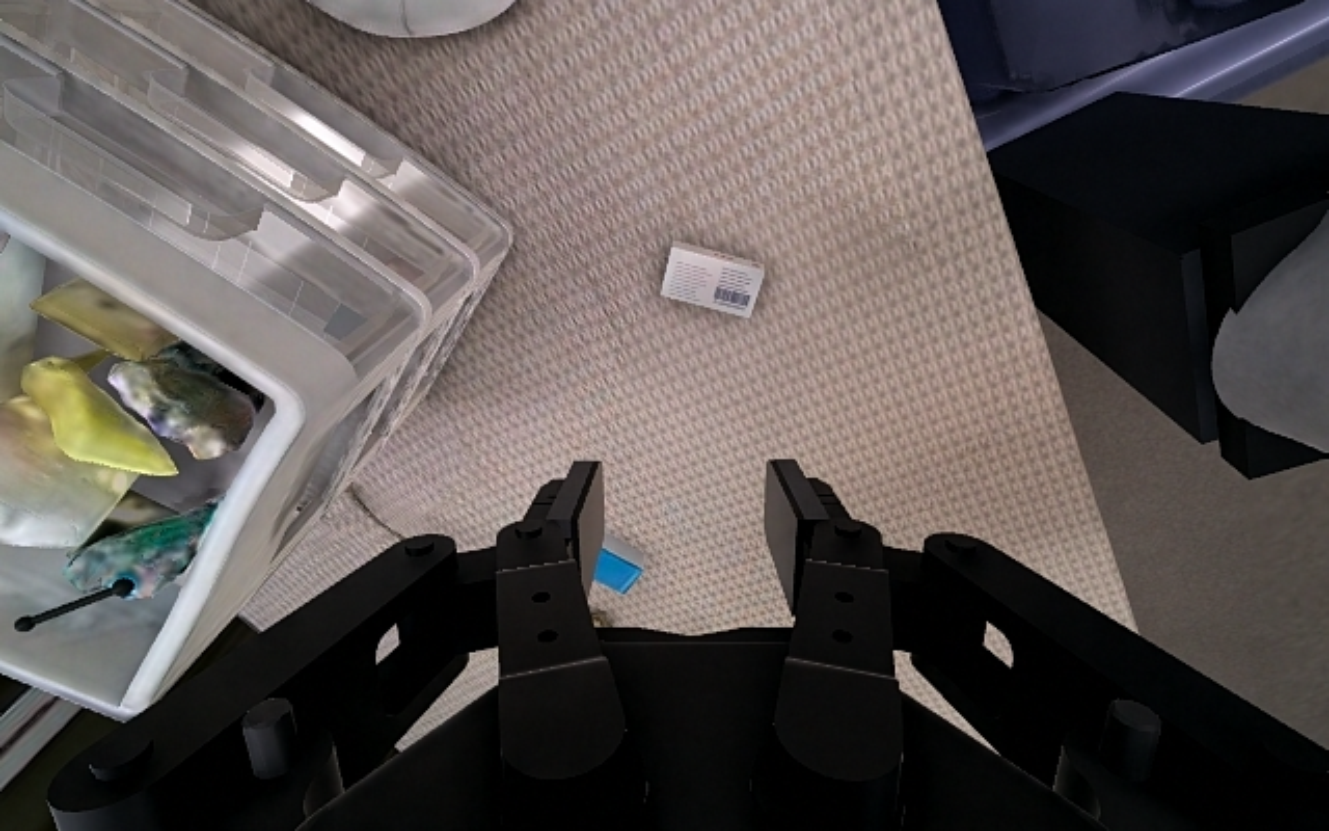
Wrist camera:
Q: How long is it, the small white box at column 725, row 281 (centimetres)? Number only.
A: 5
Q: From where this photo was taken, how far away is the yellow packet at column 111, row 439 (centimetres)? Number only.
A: 18
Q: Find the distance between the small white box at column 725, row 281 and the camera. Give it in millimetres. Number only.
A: 358
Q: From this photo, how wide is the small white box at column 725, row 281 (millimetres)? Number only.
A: 33
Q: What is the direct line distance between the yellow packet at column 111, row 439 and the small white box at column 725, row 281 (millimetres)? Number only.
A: 279
